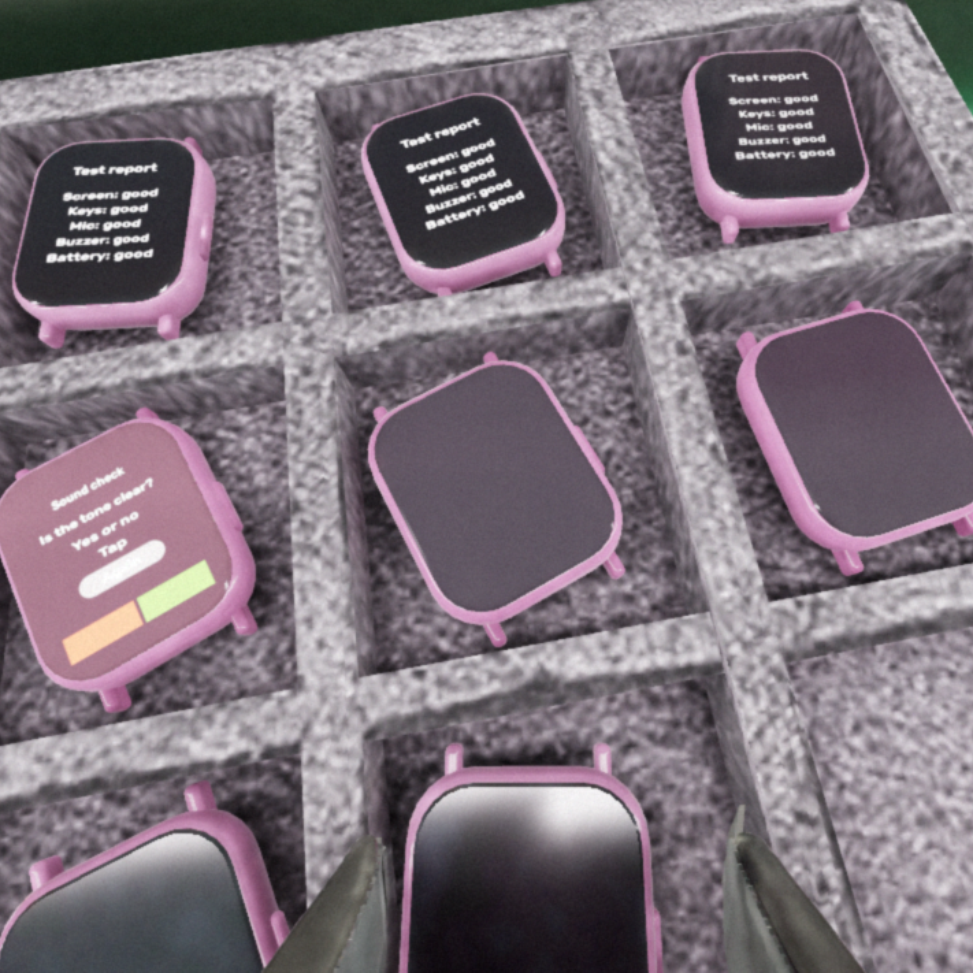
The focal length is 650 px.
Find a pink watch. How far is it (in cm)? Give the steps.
Position in the image: (519, 491)
Edge pixels: (444, 383), (550, 595)
Span in the image = √((550 - 444)² + (595 - 383)²) = 237 px
Actual span ≈ 4.4 cm
Distance = focal length · actual span / span in the image = 650 · 4.4 / 237 = 12.1 cm
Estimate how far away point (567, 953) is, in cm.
9.4
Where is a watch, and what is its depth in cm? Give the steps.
Position in the image: (461, 196)
Edge pixels: (384, 224), (551, 172)
Span in the image = √((551 - 384)² + (224 - 172)²) = 175 px
Actual span ≈ 3.8 cm
Distance = focal length · actual span / span in the image = 650 · 3.8 / 175 = 14.1 cm
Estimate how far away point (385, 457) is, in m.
0.12
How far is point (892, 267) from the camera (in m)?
0.13
